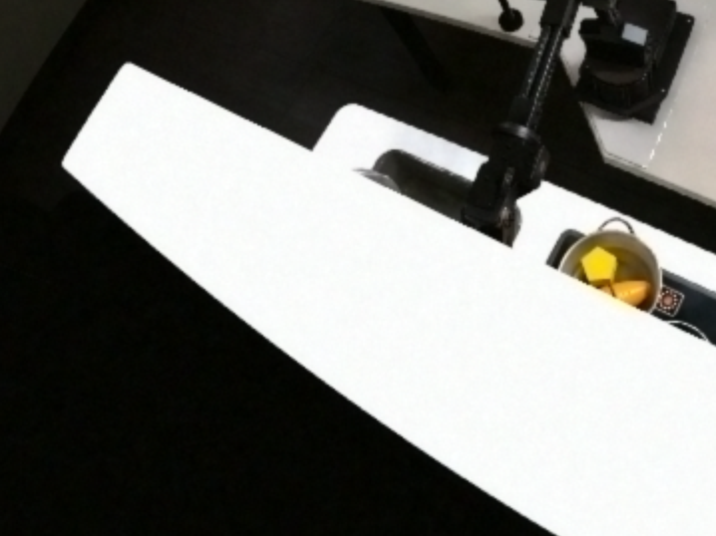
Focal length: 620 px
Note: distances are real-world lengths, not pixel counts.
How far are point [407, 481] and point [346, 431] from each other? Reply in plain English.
My estimate is 0.19 m.
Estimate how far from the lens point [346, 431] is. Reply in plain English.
About 1.39 m.
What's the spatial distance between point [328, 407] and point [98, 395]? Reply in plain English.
Looks like 0.79 m.
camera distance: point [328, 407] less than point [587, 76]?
nope
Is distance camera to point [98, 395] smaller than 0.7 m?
nope
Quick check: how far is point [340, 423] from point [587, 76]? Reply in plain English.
approx 0.92 m
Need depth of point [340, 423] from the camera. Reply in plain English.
1.40 m from the camera.
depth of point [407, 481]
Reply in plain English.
It's 1.30 m away.
